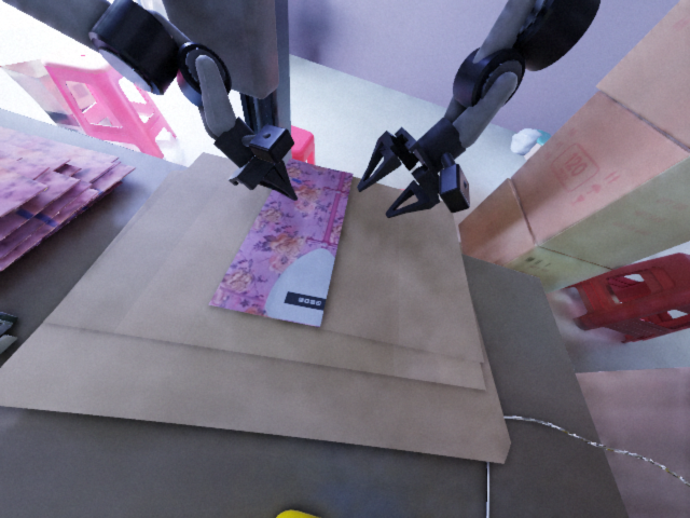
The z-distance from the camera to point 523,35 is 8 inches.
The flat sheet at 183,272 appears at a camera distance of 12 inches.
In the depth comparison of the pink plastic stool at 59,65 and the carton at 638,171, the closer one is the carton.
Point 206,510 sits 8 inches from the camera.
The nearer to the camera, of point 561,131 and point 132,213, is point 132,213.
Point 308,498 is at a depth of 9 inches.
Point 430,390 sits 11 inches from the camera.
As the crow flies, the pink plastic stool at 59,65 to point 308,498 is 80 inches.
